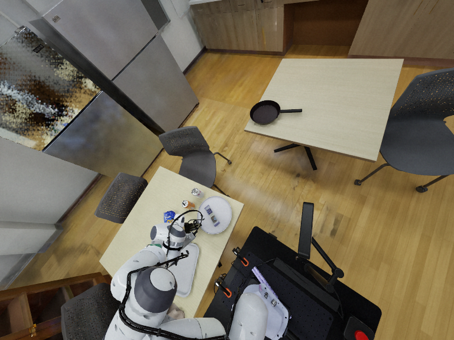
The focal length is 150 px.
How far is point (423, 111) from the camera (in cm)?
110.6
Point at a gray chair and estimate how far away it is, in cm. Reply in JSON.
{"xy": [195, 157], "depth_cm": 171.8}
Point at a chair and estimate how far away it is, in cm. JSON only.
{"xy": [432, 143], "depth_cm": 110.3}
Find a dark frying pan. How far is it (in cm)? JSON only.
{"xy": [260, 113], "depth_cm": 130.5}
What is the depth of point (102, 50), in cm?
144.6
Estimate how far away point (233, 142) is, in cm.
215.1
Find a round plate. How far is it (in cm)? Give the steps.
Location: (223, 211)
Edge pixels: (214, 195), (214, 234)
Apparent size = 234 − 195 = 39 px
Physical size ≈ 26.5 cm
Distance = focal length × physical size / apparent size = 150 × 26.5 / 39 = 101.9 cm
